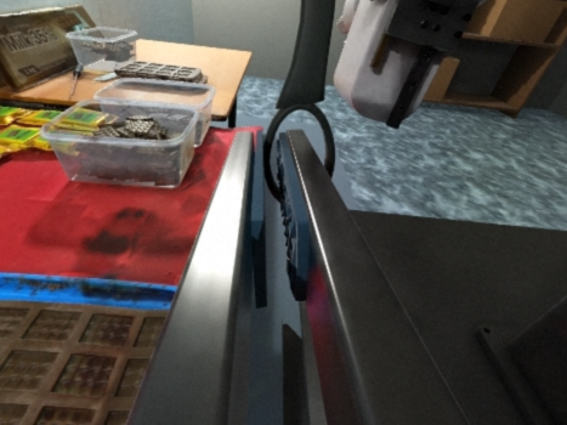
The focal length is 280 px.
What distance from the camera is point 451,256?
1.462 feet

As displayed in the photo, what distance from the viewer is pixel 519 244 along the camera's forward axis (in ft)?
1.614

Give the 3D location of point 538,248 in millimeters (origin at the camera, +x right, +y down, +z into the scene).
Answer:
(402, 45, 492)

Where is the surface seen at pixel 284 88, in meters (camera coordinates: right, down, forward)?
(-0.001, -0.037, 0.075)

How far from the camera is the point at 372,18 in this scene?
16.2 centimetres

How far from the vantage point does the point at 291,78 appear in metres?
0.074

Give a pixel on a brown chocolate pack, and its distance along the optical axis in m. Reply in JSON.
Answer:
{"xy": [10, 44], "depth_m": 0.508}

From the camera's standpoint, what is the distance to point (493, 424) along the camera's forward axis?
292mm

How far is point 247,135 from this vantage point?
0.084m

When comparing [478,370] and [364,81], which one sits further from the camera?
[478,370]

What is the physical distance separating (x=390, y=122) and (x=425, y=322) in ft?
0.889

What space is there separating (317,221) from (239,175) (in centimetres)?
2.3

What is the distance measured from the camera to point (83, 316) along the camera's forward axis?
0.249 meters

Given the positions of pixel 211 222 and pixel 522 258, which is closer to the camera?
pixel 211 222

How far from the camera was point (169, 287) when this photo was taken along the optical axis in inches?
11.25

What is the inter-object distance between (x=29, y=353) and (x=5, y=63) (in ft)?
2.101

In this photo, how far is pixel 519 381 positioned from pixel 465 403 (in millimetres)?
60

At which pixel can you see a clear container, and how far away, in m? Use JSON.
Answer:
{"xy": [173, 91], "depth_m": 0.534}
